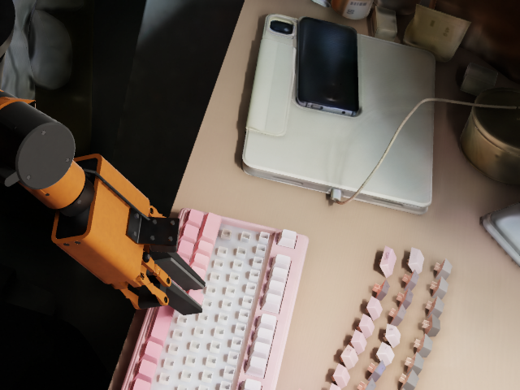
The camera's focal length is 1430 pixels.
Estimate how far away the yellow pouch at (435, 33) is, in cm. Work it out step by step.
Physical size ≈ 6.8 cm
Opposite edges: (409, 22), (459, 43)
Size in pixels = √((459 - 409)² + (43 - 22)²) = 54 px
Distance = focal length · physical size / size in pixels = 1430 · 6.8 / 54 = 180.1 cm
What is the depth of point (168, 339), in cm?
138.2
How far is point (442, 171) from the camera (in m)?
1.672
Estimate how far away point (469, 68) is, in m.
1.778
